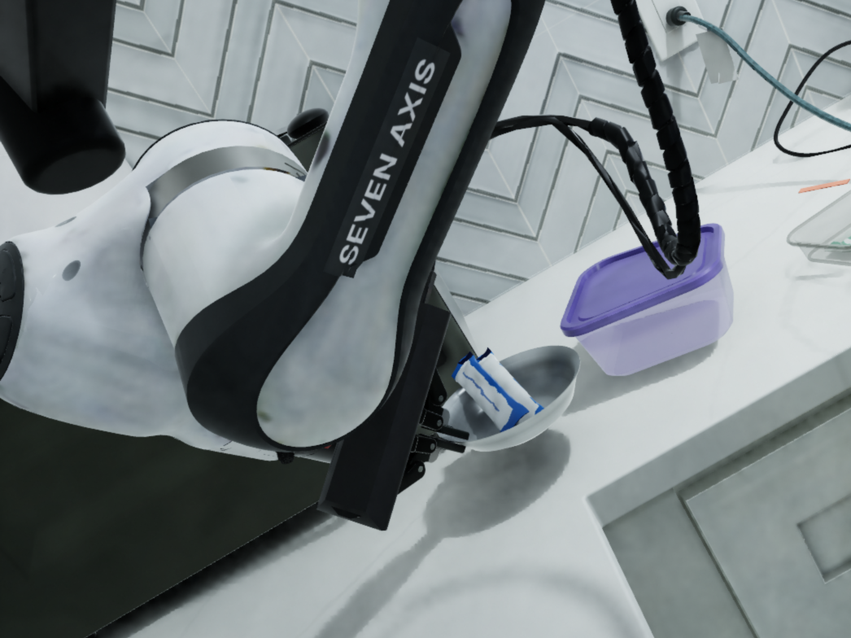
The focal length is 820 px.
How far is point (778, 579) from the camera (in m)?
0.693
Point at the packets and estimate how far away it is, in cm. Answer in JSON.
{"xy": [508, 402], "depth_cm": 67.0}
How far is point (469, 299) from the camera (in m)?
1.215
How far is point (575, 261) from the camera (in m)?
1.175
